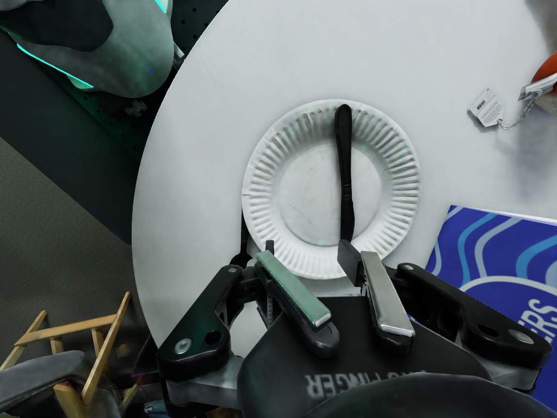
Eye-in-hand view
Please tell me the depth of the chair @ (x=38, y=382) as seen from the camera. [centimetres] 91.9
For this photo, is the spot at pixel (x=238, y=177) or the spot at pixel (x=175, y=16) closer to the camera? spot at pixel (x=238, y=177)
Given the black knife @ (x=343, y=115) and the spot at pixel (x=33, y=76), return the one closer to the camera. black knife @ (x=343, y=115)
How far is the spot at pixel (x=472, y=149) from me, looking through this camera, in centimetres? 24.1
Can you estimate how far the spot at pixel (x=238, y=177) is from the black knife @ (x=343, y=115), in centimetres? 14.4
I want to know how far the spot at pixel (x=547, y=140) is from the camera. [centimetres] 24.4
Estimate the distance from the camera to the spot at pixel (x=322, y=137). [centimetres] 22.5
